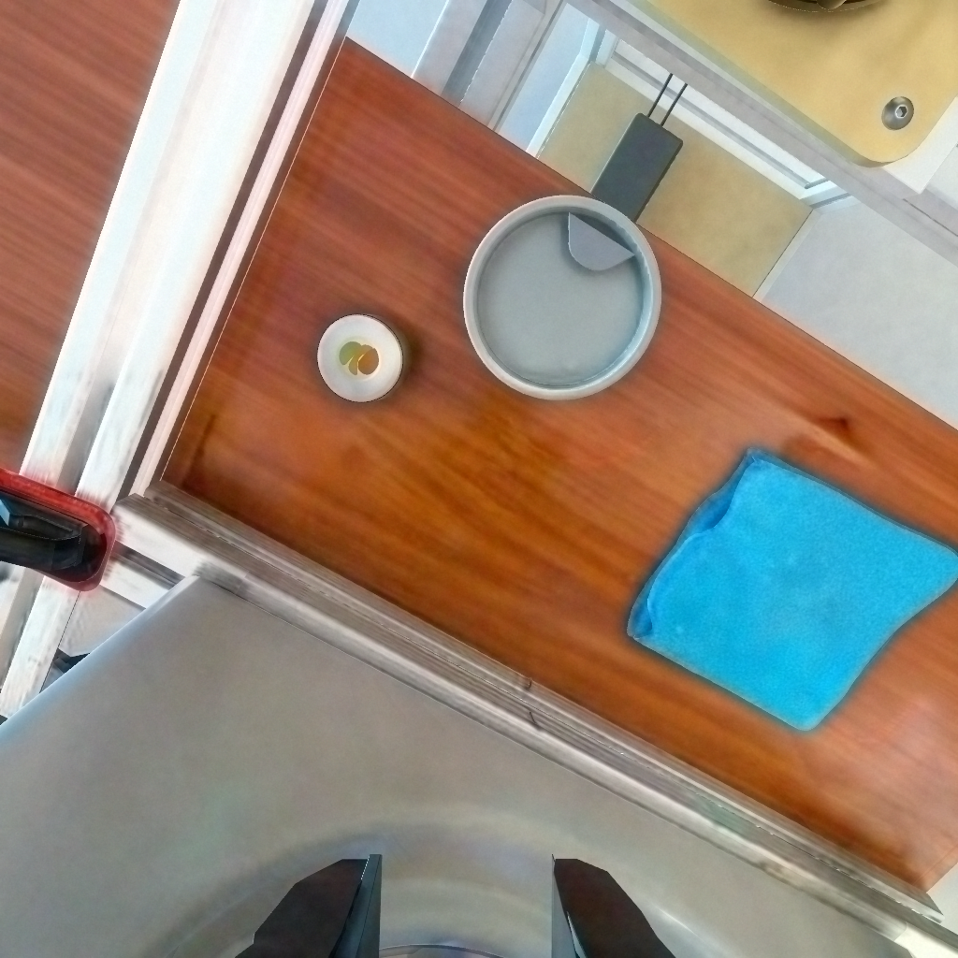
> How far should the hand move laterally to line up with the spot at pixel (x=877, y=516) in centimeters? Answer in JSON. Use signs: + is right.
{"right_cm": 17.8}
> Hey, is the hand aimed at the spot at pixel (x=178, y=856) to within about 3.9 cm? Answer in JSON.
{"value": false}
> From the tips of the fingers, how far forward along the approach axis is the spot at pixel (x=282, y=474) in centimeters? Answer in JSON.
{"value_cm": 13.9}
> Calculate the tool-frame translation, excluding approach, that aligns the gripper with the small short cylinder. Report lengths in centimeters. Answer in JSON. Count right and down as positive.
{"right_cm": -3.6, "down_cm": -14.8}
> my fingertips and the blue folded cloth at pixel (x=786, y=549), less than 10 cm apart? Answer in JSON.
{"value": false}
> Calculate the tool-frame translation, excluding approach, that aligns the gripper with the spot at pixel (x=282, y=474). Report lengths in centimeters. Answer in JSON. Count right and down as positive.
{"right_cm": -8.9, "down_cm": -10.8}
> Tell me whether the spot at pixel (x=877, y=516) is above or below the gripper axis in the wrist view, and how far. Report lengths in centimeters. Answer in JSON. Count down as positive.
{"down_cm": -8.8}
